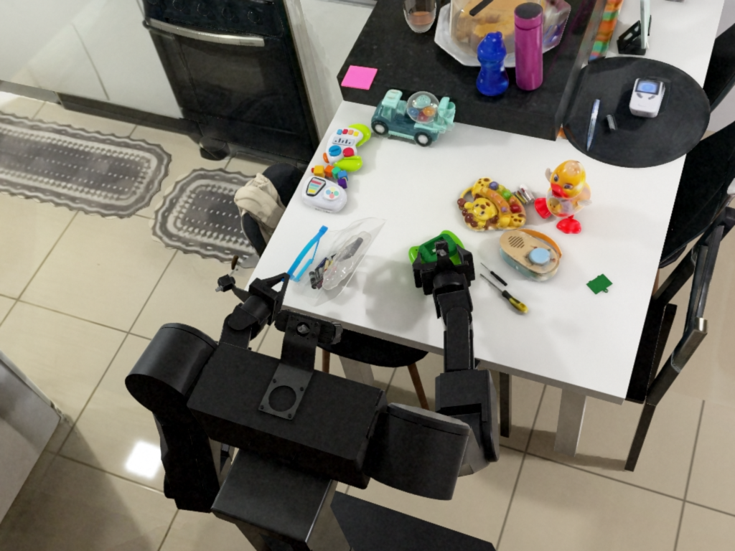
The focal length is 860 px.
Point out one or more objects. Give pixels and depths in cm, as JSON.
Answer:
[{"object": "teal toy mixer truck", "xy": [425, 124], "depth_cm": 209.9}, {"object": "blue bottle", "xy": [494, 79], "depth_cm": 203.3}, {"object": "yellow lion toy", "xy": [499, 200], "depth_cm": 196.8}, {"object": "yellow duck toy", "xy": [569, 179], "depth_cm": 180.6}, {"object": "beige cloth", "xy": [264, 196], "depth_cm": 208.7}, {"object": "round black placemat", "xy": [628, 136], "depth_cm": 205.9}]

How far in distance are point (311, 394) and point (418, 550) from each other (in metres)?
1.082

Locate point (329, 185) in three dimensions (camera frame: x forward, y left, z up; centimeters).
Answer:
(206.3, 9.2, 21.6)

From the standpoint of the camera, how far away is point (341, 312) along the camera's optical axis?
189.3 centimetres

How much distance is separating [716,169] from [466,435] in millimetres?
1372

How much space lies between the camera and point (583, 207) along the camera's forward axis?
196.5cm

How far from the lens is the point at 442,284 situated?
1757 mm

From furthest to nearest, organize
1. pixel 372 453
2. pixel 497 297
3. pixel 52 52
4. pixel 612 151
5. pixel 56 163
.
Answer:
pixel 56 163
pixel 52 52
pixel 612 151
pixel 497 297
pixel 372 453

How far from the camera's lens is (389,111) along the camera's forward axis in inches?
82.60

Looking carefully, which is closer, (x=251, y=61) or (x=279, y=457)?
(x=279, y=457)

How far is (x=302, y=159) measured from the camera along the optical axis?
308.4 centimetres

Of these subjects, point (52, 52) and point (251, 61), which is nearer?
point (251, 61)

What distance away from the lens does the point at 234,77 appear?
2874mm

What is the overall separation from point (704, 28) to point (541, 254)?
2.836 feet

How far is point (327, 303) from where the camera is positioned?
6.269 ft

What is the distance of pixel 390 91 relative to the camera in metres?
2.111

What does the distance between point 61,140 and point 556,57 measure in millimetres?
2142

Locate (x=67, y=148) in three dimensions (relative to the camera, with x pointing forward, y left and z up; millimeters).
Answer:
(3408, 1191, 505)
